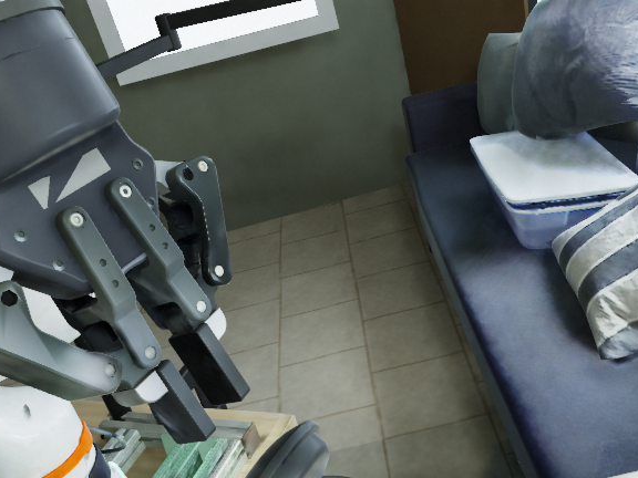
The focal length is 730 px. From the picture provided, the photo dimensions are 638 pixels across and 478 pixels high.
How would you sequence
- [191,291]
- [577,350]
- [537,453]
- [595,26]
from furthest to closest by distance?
[595,26] → [577,350] → [537,453] → [191,291]

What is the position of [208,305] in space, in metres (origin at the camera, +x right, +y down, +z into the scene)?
(-0.046, 0.028, 0.307)

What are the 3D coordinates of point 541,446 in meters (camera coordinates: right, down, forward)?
(0.408, 0.382, 1.325)

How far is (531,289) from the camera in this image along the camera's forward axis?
1.761m

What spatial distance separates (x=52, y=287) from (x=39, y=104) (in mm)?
67

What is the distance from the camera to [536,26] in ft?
6.196

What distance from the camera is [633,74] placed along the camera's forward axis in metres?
1.666

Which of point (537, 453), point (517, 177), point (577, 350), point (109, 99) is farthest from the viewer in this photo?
point (517, 177)

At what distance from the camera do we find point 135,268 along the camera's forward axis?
12.14 inches

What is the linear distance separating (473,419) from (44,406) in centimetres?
147.9

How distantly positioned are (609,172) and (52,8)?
1.741 m

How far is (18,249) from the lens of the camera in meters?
0.255

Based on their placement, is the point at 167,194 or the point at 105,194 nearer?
the point at 105,194

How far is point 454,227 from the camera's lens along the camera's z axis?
6.968 ft

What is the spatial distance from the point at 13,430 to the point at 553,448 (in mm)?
947

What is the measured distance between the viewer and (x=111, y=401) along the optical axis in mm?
1147

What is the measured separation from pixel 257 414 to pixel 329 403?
3.776 ft

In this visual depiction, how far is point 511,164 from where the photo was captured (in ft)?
6.550

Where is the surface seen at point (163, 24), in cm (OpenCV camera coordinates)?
(-25.0, -34.4, 117.6)

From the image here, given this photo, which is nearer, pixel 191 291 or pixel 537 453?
pixel 191 291

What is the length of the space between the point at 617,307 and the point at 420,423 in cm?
79.9

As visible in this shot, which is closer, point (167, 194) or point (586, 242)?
point (167, 194)

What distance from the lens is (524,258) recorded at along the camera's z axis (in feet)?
6.193
